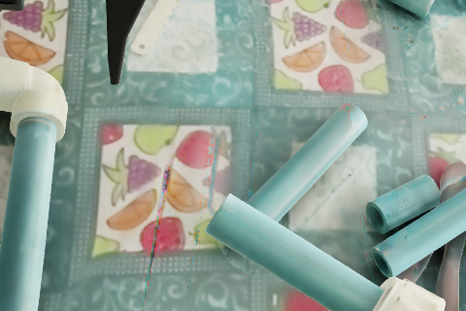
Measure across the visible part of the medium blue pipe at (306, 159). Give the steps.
Real span ≈ 2.1 cm
Edge pixels: (297, 150), (321, 174)
Span in the image = √((321 − 297)² + (174 − 150)²) = 34 px
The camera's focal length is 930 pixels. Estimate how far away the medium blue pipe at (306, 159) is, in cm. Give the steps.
Distance from the camera = focal length × real span / span in the image = 930 × 2.1 / 34 = 57.4 cm
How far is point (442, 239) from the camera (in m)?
0.547
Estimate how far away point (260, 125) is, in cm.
58.8
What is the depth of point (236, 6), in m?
0.629
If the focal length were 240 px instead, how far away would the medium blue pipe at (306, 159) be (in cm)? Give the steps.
Distance from the camera = focal length × real span / span in the image = 240 × 2.1 / 34 = 14.8 cm
